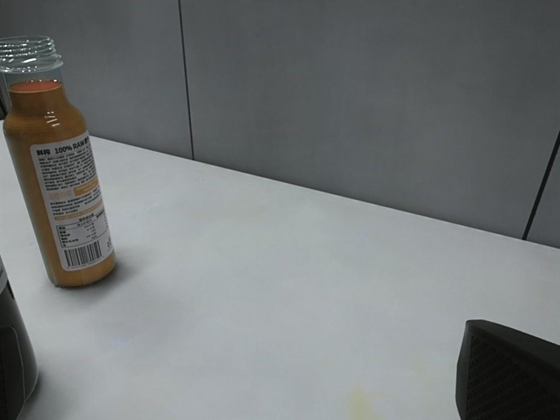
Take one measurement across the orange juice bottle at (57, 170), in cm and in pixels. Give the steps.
Physical size ~ 18.5 cm
Opposite edges: (16, 36), (92, 283)
Size in the image = sqrt((92 - 16)**2 + (283 - 36)**2) = 258 px
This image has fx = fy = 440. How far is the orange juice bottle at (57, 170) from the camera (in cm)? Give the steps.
Depth = focal length * physical size / size in the image = 440 * 18.5 / 258 = 31.6 cm
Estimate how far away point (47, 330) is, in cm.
31.2
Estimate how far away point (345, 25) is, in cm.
41.8
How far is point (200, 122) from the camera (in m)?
0.559
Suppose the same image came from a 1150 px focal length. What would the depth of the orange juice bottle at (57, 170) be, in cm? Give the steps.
Depth = focal length * physical size / size in the image = 1150 * 18.5 / 258 = 82.5 cm
